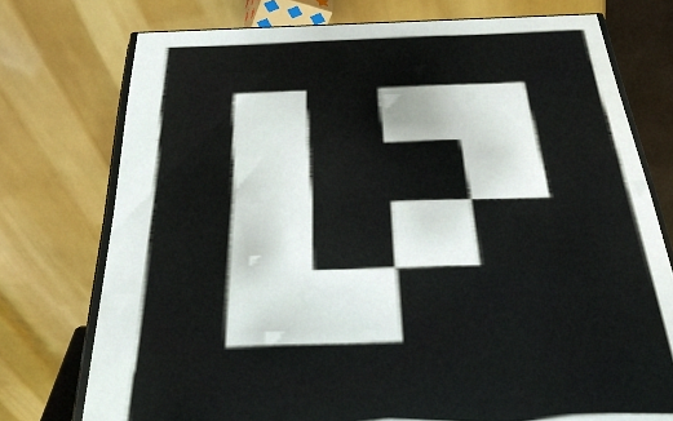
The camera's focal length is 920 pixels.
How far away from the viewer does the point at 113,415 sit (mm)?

80 millimetres

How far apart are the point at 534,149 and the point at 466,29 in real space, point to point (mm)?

20 millimetres

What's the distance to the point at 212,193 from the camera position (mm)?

95 millimetres

